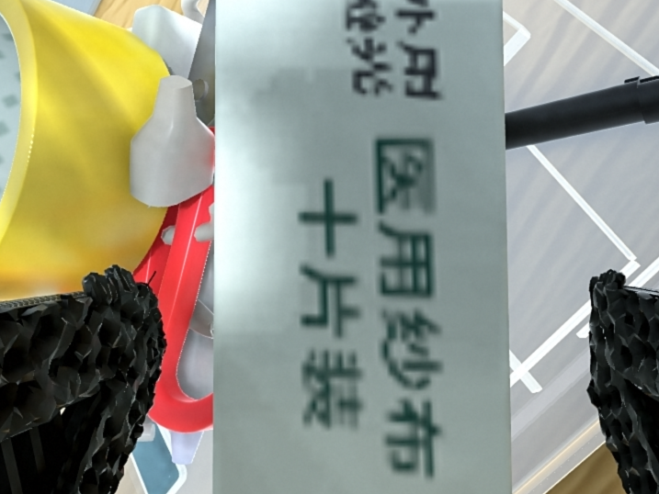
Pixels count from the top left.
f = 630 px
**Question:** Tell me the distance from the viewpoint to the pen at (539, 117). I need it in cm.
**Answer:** 15.2

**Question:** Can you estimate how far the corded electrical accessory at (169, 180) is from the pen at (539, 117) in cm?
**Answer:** 9.7

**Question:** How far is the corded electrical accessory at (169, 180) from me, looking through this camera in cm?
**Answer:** 16.7

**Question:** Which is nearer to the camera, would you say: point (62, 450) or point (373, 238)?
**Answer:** point (62, 450)

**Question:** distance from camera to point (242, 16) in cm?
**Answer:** 10.7

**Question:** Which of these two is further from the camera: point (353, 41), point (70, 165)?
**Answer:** point (70, 165)

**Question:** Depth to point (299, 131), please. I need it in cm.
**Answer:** 10.6

